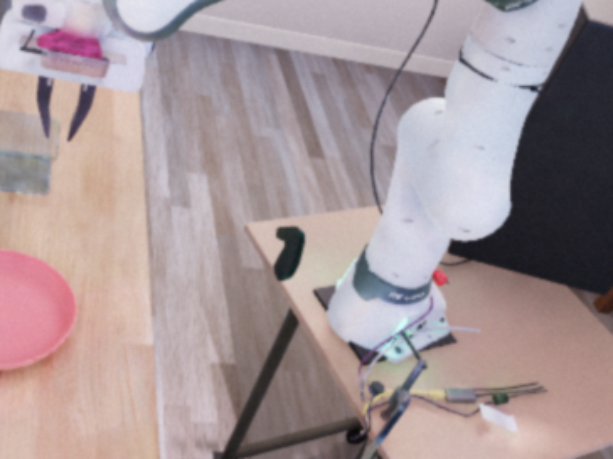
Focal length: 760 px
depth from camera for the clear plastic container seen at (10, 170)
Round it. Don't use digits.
One hundred seven centimetres
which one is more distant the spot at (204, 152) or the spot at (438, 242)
The spot at (204, 152)
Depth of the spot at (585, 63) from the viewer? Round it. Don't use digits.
One hundred thirty centimetres
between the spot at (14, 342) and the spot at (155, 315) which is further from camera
The spot at (155, 315)
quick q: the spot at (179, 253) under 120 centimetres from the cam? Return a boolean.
False
